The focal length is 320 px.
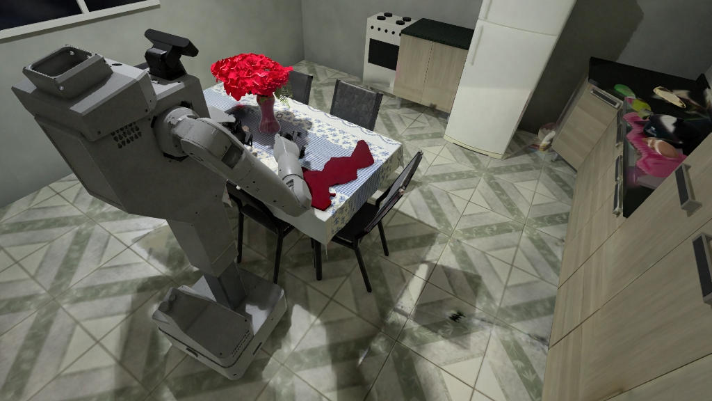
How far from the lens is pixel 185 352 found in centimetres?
178.8

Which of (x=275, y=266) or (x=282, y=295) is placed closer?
(x=282, y=295)

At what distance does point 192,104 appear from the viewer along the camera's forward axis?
102.8cm

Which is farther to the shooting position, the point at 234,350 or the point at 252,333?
the point at 252,333

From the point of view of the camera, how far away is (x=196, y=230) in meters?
1.249

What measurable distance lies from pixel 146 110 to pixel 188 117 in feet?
0.429

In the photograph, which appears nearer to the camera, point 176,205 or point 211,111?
point 176,205

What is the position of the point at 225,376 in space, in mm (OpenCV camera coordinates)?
(-694, 935, 1707)

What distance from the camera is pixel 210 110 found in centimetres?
156.2

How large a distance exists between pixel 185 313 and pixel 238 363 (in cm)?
40.8

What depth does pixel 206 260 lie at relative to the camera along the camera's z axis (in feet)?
4.606

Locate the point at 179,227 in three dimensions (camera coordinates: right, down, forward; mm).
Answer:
(-723, 112, 1309)

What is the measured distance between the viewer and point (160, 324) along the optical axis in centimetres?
159.5

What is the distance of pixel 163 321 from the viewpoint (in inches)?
60.28

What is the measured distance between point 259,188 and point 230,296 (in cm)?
89.9

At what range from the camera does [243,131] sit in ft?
5.627

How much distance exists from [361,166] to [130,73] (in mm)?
1170

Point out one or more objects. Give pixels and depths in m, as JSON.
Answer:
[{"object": "dark red cloth", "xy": [344, 174], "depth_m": 1.751}, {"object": "black dining chair", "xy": [353, 227], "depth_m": 1.969}, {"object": "red artificial flowers", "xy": [240, 75], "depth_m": 1.696}]
